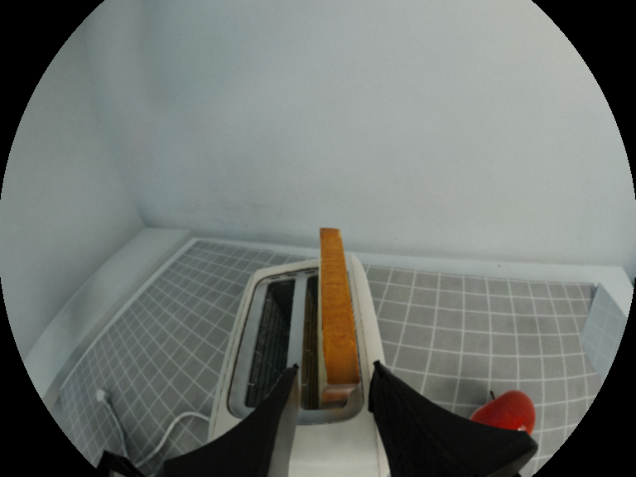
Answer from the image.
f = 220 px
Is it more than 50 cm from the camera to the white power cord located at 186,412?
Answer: no
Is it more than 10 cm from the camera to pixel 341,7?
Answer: yes
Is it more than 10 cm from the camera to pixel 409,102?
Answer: yes
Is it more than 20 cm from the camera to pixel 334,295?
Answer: no
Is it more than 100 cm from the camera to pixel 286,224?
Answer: no
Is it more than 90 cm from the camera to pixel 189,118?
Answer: no
